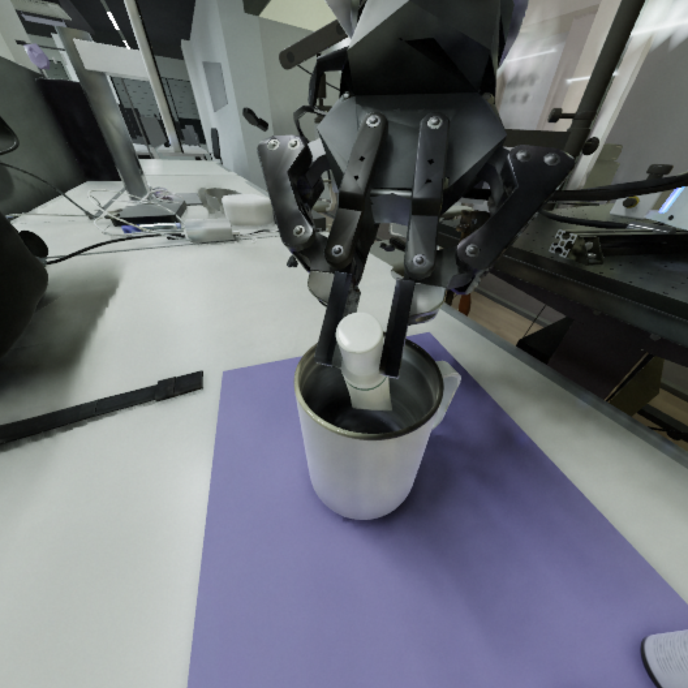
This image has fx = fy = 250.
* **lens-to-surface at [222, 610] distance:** 14.8 cm.
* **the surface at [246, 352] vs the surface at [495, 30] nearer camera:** The surface at [495, 30].
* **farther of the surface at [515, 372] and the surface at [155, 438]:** The surface at [515, 372].
